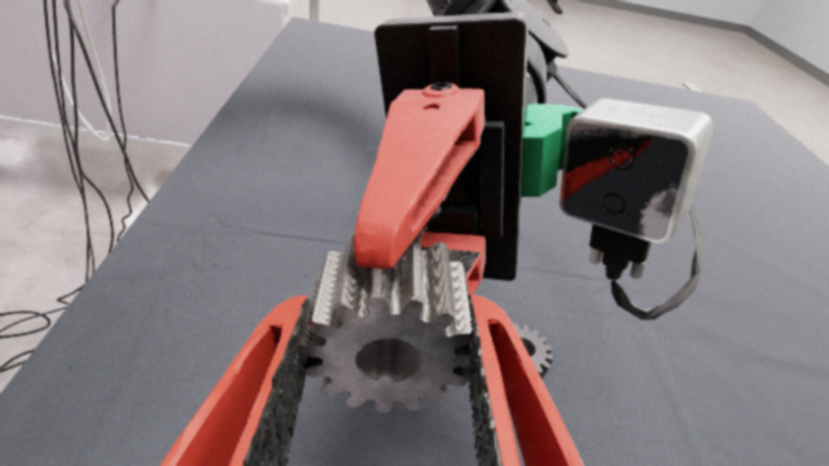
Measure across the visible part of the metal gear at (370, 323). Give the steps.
Actual size ≈ 3.7 cm
Opposite edges: (305, 320), (471, 329)
Size in the image = √((471 - 305)² + (329 - 320)²) = 166 px
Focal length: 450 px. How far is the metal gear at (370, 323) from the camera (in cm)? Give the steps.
Distance = focal length × actual size / size in the image = 450 × 3.7 / 166 = 10.0 cm
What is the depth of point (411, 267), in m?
0.104
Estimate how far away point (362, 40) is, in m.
0.783
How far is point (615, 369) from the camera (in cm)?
35.3
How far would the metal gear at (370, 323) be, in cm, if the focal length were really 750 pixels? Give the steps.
Distance = focal length × actual size / size in the image = 750 × 3.7 / 166 = 16.7 cm
